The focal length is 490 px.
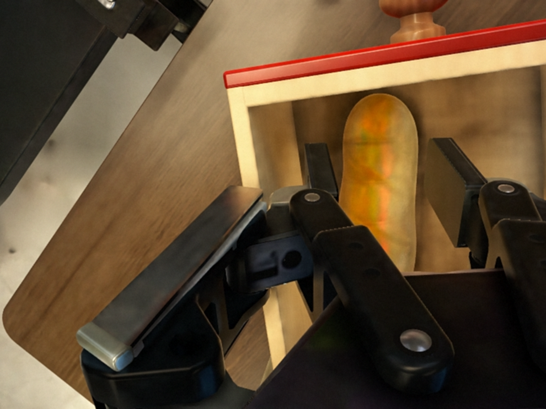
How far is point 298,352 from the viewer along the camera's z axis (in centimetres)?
8.4

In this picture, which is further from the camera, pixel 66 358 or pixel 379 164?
pixel 66 358

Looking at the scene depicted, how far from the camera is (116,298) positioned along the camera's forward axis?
90mm

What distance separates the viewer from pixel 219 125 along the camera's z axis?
9.48 inches

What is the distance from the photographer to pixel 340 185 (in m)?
0.220

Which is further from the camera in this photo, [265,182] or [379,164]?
[379,164]

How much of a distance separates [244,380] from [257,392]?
20.7 cm

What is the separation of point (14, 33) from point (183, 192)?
0.111 m

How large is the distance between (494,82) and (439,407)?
0.164 m

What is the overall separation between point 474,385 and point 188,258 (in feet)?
0.187

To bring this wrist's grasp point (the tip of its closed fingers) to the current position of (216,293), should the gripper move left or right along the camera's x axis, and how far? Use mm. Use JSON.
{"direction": "left", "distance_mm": 49}

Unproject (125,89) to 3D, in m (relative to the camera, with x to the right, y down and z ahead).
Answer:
(-0.299, -0.235, 0.999)

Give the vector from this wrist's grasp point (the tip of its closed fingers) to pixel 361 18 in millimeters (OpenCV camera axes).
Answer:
(3, -69, 45)

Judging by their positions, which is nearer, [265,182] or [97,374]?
[97,374]

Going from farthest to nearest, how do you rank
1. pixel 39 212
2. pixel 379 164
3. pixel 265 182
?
1. pixel 39 212
2. pixel 379 164
3. pixel 265 182

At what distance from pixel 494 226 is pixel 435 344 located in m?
0.046

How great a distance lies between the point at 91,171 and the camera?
3.469 ft

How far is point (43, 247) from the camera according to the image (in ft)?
3.693

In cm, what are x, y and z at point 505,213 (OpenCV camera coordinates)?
(5.5, 0.2, 11.4)

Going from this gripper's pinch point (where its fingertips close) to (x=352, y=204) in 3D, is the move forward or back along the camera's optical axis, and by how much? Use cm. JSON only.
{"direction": "forward", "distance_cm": 3.0}

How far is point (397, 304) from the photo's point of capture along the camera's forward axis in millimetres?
83

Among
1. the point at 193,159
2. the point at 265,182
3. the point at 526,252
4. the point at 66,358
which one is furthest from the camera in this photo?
the point at 66,358

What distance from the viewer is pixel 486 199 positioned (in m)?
0.121

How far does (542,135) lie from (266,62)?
125 millimetres

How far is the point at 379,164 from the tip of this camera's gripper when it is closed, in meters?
0.019

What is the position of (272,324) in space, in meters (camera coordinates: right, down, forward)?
(0.000, 0.037, 0.151)

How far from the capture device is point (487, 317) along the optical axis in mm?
88
